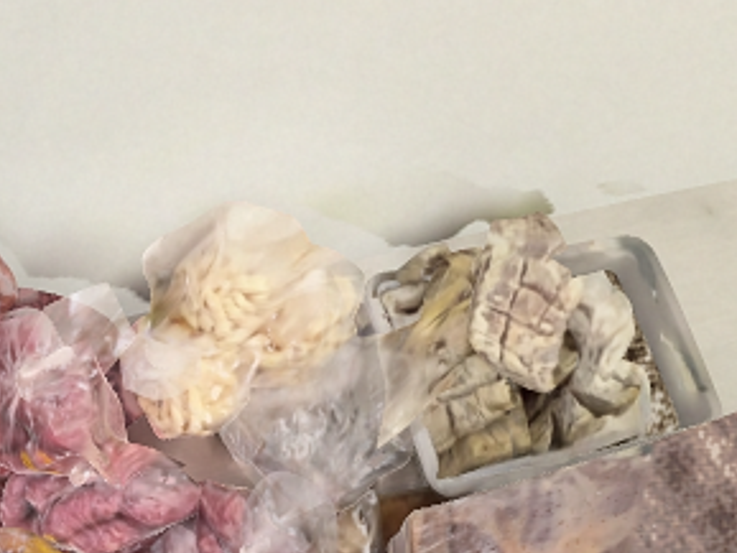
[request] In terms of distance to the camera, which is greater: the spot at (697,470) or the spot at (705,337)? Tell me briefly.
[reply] The spot at (705,337) is the more distant one.
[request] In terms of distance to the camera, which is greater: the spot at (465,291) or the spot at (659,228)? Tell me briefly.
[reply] The spot at (659,228) is the more distant one.
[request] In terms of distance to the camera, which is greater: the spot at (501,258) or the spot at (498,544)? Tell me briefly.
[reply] The spot at (501,258) is the more distant one.
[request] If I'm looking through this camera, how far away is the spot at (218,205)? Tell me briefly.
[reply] Somewhere near 0.882m.
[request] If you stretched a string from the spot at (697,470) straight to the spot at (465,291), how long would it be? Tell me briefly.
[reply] roughly 0.348m
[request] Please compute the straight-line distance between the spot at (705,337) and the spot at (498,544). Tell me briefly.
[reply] It's about 0.547m.
